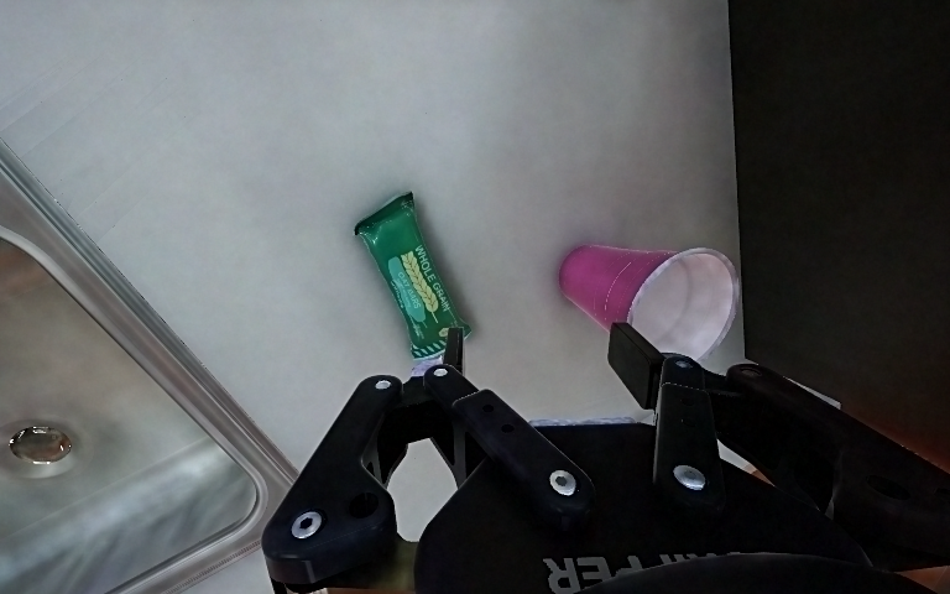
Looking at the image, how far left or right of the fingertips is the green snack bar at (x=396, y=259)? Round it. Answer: left by 9 cm
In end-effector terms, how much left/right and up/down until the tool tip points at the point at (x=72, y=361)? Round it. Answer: left by 41 cm, down by 9 cm
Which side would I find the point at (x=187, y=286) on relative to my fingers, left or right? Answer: left
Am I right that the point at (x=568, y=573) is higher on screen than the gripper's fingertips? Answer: no
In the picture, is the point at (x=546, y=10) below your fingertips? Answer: no
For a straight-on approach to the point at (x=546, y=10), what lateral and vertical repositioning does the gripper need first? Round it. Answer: right by 3 cm, up by 19 cm
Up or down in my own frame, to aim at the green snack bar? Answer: up
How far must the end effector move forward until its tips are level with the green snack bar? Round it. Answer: 10 cm
